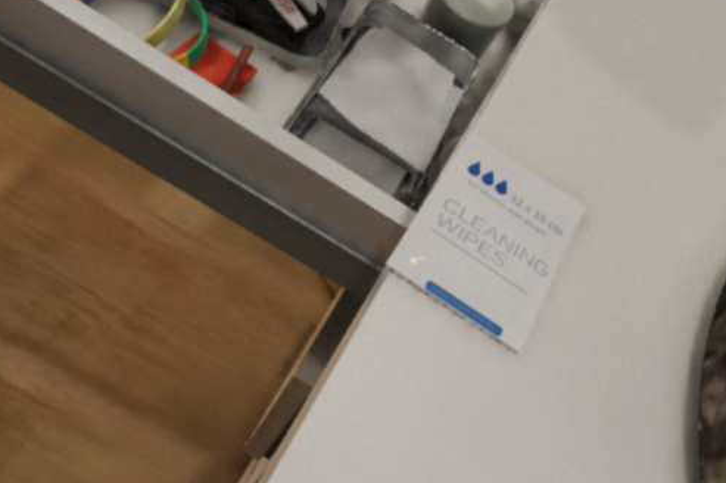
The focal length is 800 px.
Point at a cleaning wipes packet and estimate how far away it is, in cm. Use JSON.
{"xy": [502, 233], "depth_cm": 29.4}
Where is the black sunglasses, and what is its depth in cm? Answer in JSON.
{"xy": [286, 2], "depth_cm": 45.8}
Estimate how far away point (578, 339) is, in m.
0.29
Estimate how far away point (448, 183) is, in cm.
29.5
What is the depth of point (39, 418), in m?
0.88
